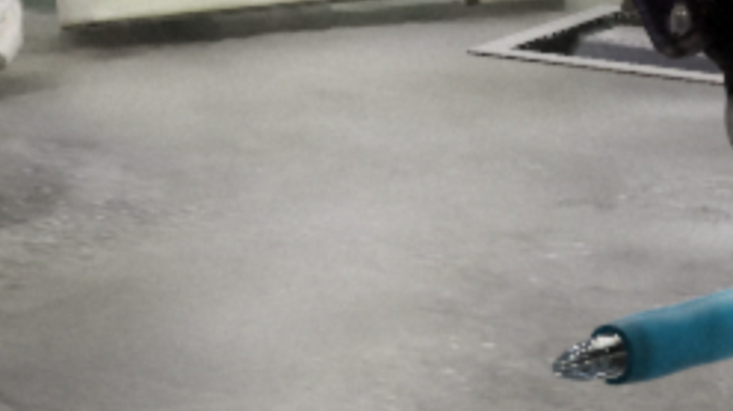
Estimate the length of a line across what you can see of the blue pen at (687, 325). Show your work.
Physical size ≈ 1.1 cm
Edge pixels: (681, 301), (698, 366)
Apparent size = √((698 − 681)² + (366 − 301)²) = 67 px
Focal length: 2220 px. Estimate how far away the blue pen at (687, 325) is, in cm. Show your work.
Distance = focal length × physical size ÷ apparent size = 2220 × 1.1 ÷ 67 = 36.4 cm
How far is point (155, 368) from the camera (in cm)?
56.6
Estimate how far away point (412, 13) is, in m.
1.044
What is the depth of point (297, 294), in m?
0.627
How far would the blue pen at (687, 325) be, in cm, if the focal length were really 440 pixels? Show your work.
Distance = focal length × physical size ÷ apparent size = 440 × 1.1 ÷ 67 = 7.2 cm
